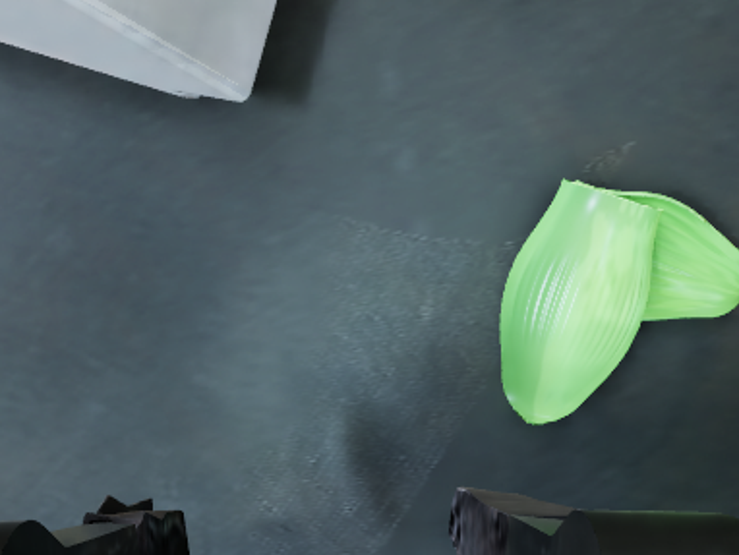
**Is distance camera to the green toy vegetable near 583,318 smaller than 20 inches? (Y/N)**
Y

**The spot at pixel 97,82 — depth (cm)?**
The spot at pixel 97,82 sits about 25 centimeters away.

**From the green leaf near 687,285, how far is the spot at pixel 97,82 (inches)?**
That's roughly 6 inches.

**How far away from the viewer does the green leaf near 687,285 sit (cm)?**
The green leaf near 687,285 sits about 26 centimeters away.

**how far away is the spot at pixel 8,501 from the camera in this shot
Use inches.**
Looks like 10 inches.

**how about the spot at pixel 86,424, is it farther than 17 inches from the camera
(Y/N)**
N

